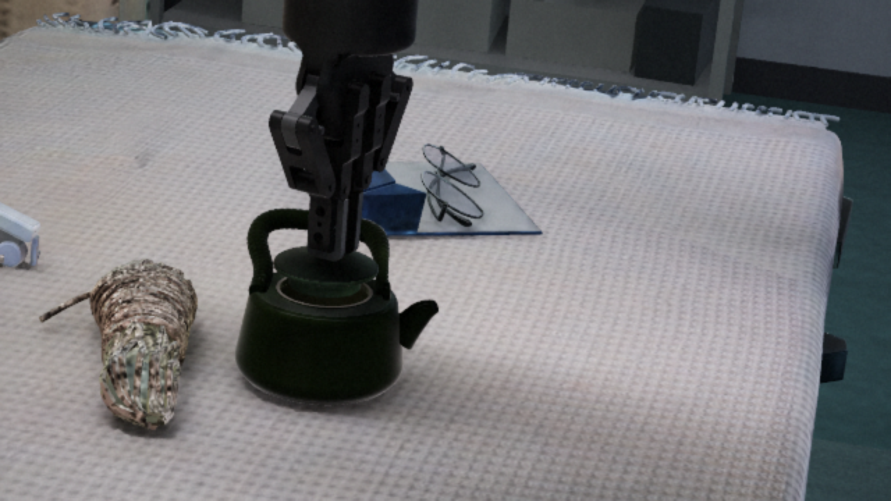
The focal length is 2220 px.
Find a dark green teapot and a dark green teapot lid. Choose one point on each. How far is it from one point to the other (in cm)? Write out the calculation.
Dark green teapot: at (279, 345), depth ≈ 126.1 cm
Dark green teapot lid: at (325, 273), depth ≈ 126.5 cm
Difference across the image ≈ 4.9 cm
Depth difference = 126.5 - 126.1 = 0.4 cm
Distance = √(difference across the image² + depth difference²) = √(4.9² + 0.4²) = 4.9 cm
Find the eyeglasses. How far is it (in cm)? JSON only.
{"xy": [443, 166], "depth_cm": 165.7}
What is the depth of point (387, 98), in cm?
125.8
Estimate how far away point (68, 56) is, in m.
1.927
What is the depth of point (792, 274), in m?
1.555
